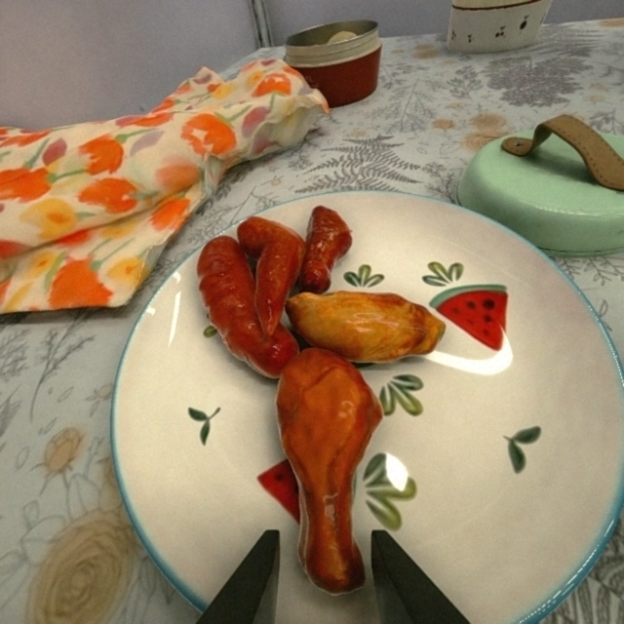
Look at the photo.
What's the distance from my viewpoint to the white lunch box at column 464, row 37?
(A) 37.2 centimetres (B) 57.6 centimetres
(A)
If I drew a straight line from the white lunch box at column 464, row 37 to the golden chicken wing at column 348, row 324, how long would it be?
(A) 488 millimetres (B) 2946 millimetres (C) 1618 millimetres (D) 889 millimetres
(A)
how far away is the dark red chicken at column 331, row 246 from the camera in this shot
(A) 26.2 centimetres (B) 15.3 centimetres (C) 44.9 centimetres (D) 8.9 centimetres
(B)
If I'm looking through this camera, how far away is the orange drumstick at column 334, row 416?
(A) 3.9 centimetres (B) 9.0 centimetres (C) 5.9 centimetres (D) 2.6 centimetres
(B)
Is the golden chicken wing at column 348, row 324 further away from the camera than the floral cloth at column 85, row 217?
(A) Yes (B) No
(B)
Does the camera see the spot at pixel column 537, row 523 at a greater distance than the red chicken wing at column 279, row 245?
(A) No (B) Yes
(A)
